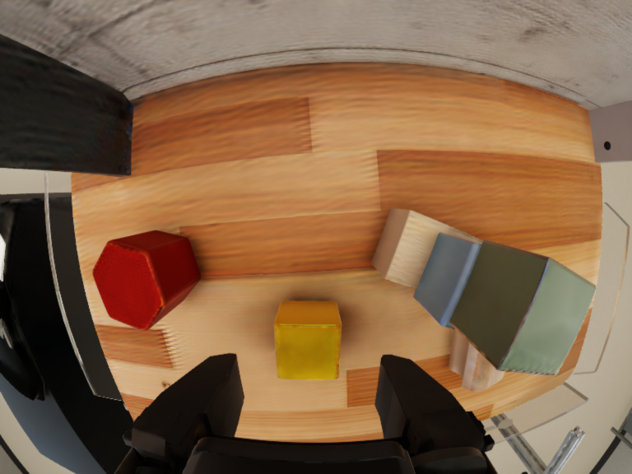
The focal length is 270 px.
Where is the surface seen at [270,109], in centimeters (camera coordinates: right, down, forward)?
(-2.3, -6.4, 12.5)

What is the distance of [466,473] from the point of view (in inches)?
1.44

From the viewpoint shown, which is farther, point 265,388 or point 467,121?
point 265,388

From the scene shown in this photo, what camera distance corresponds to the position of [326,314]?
4.72 inches

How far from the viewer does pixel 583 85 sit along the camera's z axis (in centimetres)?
9.3

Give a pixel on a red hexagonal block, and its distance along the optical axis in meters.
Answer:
[153,283], 0.094 meters

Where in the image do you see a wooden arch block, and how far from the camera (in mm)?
(397, 260), 106 mm

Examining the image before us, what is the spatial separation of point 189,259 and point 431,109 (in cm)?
14.7

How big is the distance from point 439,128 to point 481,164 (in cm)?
3.2

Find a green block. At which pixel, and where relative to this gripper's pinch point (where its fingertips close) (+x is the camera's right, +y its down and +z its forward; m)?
[546, 316], offset (0.058, -0.034, -0.047)

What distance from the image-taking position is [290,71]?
12.2cm

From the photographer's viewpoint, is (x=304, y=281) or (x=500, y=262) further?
(x=304, y=281)

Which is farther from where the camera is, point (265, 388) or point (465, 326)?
point (265, 388)

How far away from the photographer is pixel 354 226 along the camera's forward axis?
0.438ft

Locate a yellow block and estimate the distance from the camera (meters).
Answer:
(318, 334), 0.109 meters

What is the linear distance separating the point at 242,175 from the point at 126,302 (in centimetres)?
8.1

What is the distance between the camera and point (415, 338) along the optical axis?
14.2 centimetres

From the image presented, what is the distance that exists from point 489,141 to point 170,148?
0.580 ft

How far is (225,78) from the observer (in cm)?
12.2

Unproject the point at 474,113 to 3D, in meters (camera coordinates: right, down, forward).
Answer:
(0.089, -0.070, 0.125)

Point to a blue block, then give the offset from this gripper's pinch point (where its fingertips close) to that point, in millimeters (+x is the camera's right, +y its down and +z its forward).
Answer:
(448,267), offset (49, -43, -8)

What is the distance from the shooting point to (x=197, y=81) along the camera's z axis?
122 millimetres
